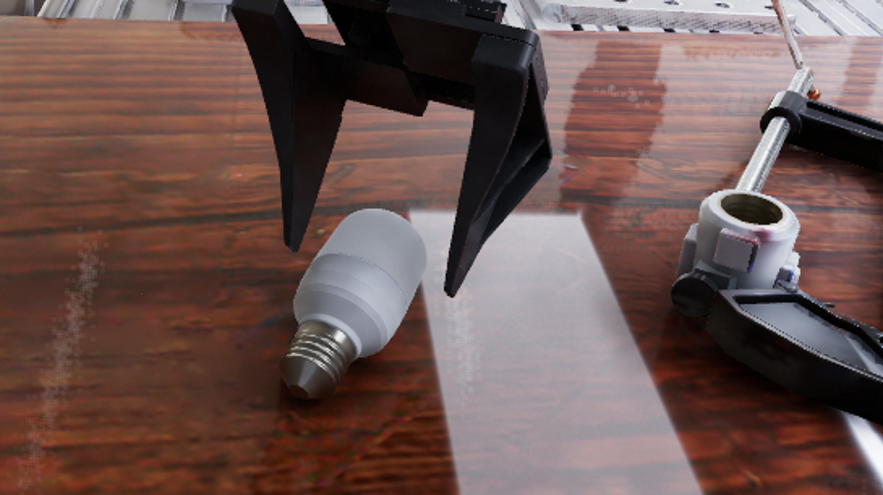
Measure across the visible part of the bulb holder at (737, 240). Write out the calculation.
Actual span: about 5.1 cm
Edges: (685, 236), (793, 243)
Span in the image = sqrt((793 - 685)^2 + (243 - 236)^2) = 108 px
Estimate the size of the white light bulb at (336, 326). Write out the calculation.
Actual span: about 9.4 cm
Edges: (296, 396), (400, 215)
Span in the image = sqrt((400 - 296)^2 + (396 - 215)^2) = 209 px
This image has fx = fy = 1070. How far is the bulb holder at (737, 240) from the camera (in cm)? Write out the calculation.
Distance = focal length * actual span / span in the image = 1070 * 5.1 / 108 = 50.5 cm
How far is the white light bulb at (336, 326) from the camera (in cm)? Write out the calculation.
Distance = focal length * actual span / span in the image = 1070 * 9.4 / 209 = 48.1 cm
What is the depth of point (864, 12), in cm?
98.2
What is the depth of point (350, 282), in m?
0.450
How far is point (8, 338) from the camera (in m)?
0.467
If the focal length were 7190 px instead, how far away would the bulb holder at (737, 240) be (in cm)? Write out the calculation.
Distance = focal length * actual span / span in the image = 7190 * 5.1 / 108 = 339.5 cm
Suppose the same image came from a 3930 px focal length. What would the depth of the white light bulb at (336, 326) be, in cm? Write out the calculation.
Distance = focal length * actual span / span in the image = 3930 * 9.4 / 209 = 176.8 cm
